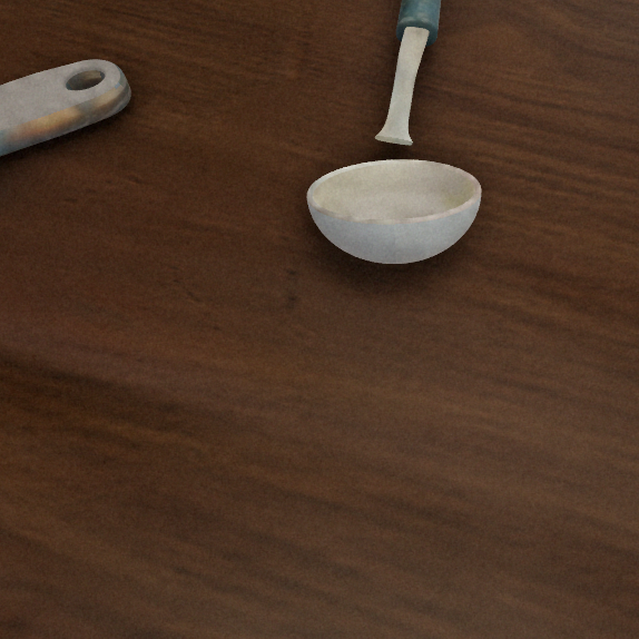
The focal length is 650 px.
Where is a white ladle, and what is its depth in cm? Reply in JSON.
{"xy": [381, 209], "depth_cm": 19.6}
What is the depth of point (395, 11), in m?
0.236
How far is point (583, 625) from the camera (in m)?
0.149
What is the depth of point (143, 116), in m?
0.212
